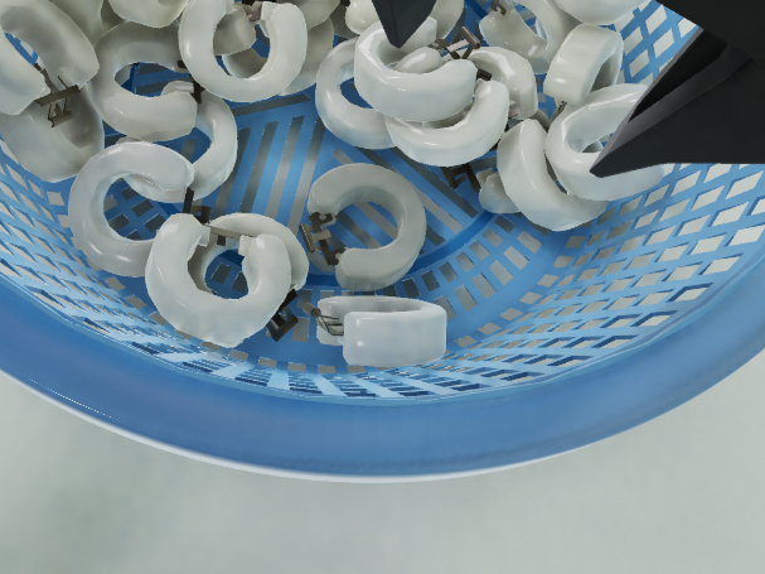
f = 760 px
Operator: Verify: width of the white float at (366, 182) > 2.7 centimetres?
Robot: yes
